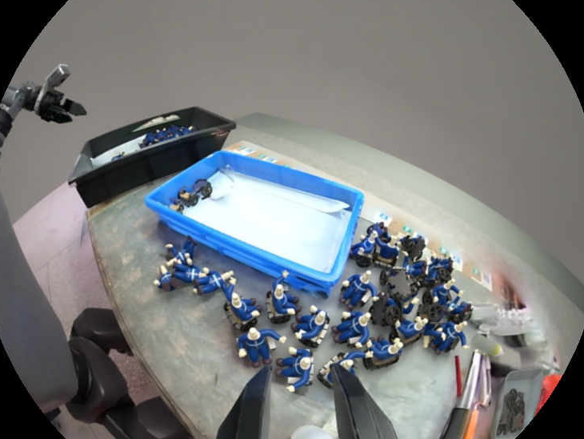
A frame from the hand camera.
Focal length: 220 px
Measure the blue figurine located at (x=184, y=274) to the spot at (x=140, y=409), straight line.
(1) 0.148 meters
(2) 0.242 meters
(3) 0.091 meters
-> (2)
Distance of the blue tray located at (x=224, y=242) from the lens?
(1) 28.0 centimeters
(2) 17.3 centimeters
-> (1)
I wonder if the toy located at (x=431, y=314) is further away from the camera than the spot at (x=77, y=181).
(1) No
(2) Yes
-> (1)
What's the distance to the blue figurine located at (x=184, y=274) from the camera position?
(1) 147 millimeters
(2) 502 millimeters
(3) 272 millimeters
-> (3)
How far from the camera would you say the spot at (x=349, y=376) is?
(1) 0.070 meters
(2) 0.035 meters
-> (1)
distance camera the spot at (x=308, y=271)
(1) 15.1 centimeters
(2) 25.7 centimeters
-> (2)
